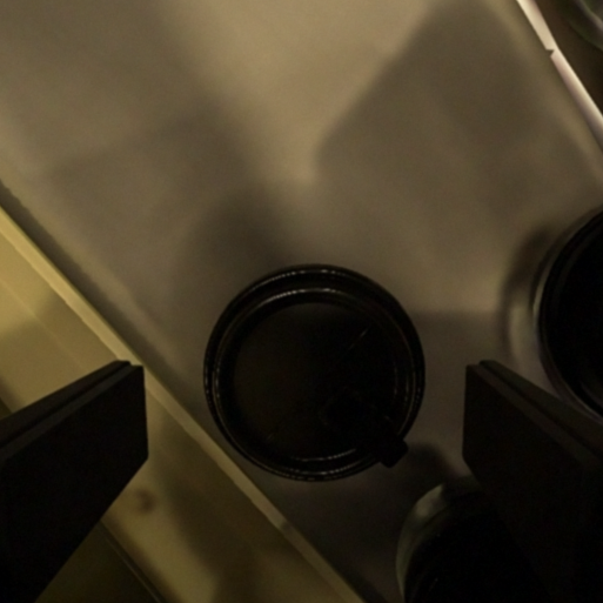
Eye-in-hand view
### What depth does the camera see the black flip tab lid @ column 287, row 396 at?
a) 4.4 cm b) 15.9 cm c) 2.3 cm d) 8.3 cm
b) 15.9 cm

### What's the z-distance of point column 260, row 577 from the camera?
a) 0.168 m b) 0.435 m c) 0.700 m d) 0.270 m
a) 0.168 m

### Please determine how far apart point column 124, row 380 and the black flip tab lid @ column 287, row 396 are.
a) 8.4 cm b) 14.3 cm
a) 8.4 cm

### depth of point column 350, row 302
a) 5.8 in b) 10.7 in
a) 5.8 in

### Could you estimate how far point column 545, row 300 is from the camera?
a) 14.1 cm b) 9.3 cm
a) 14.1 cm

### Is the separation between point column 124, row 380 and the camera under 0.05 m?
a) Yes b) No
b) No

